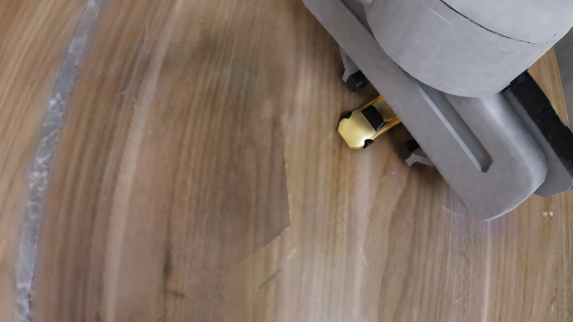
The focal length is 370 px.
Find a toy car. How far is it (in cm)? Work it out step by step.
Position in the image: (370, 127)
Endpoints: (356, 110), (377, 137)
Span in pixels = sqrt((377 - 356)**2 + (137 - 110)**2) = 34 px
Real span ~ 2.6 cm
Distance = focal length * real span / span in pixels = 370 * 2.6 / 34 = 28.3 cm
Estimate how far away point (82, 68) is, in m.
0.28
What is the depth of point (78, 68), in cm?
27.6
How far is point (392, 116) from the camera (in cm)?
27.3
